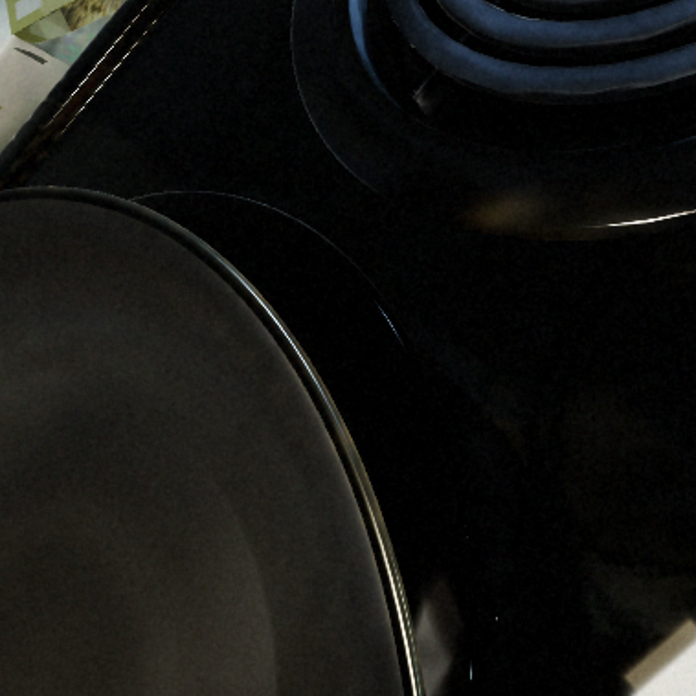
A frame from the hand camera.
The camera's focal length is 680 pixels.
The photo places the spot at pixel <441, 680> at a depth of 13.9cm.
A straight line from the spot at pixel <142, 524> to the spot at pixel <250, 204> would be 9.3cm long.
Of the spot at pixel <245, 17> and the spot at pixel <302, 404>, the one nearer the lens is the spot at pixel <302, 404>.
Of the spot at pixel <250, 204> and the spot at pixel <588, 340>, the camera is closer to the spot at pixel <588, 340>.
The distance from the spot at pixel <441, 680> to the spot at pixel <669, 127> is 14.5cm.
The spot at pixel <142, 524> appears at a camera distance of 16.0cm.
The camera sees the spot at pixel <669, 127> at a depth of 17.9cm.
